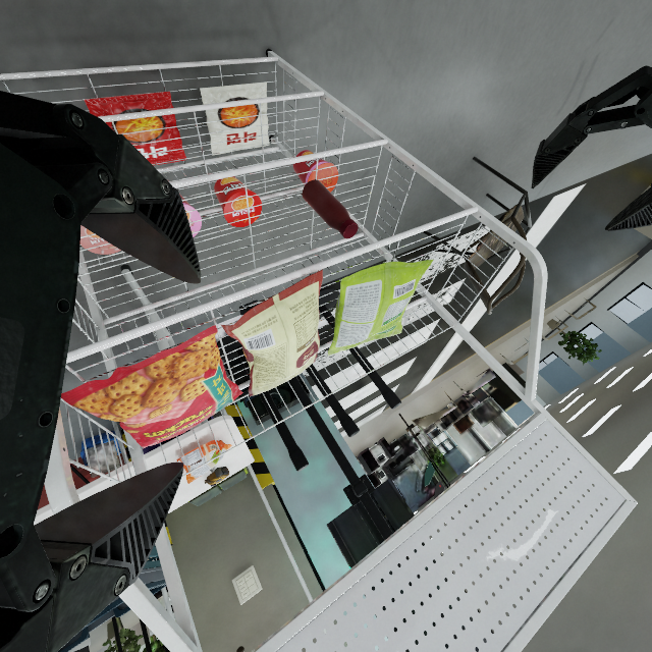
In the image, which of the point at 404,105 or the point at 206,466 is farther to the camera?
the point at 404,105

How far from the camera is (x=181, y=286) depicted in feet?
4.731

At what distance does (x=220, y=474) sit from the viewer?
3.806 ft

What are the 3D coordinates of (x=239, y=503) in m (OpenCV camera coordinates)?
(-0.503, 1.038, 1.852)

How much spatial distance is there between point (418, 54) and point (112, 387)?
1549mm

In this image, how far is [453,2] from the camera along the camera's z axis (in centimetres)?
116.1

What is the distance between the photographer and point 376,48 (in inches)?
44.56

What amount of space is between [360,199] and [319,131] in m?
0.462

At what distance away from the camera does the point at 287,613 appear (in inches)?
62.75

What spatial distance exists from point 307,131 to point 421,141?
2.227 feet

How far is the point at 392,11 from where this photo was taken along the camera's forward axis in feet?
3.517

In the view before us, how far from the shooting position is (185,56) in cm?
87.1

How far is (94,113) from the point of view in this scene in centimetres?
78.6

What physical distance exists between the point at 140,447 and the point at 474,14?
1818 millimetres

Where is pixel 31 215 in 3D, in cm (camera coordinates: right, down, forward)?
(-6.0, -2.2, 6.4)

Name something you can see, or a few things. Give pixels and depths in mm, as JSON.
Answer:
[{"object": "white wire rack", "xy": [566, 566], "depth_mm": 481}, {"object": "green snack bag", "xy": [363, 296], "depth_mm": 497}, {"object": "red snack bag", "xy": [159, 384], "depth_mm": 383}]

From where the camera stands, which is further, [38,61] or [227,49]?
[227,49]
